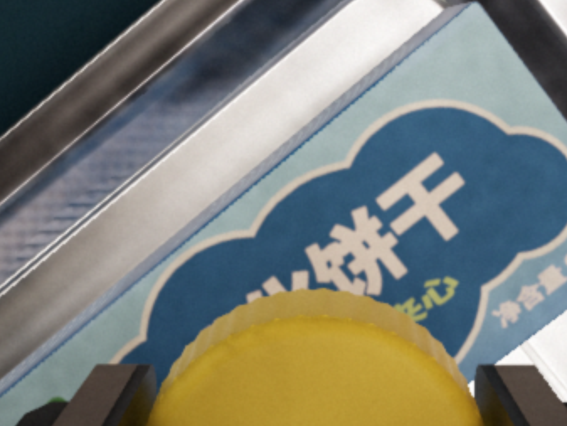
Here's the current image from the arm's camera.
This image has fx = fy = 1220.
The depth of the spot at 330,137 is 220mm.
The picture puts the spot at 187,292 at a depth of 224mm.
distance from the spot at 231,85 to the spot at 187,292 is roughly 57mm
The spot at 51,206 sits 260mm from the camera.
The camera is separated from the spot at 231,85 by 262mm.
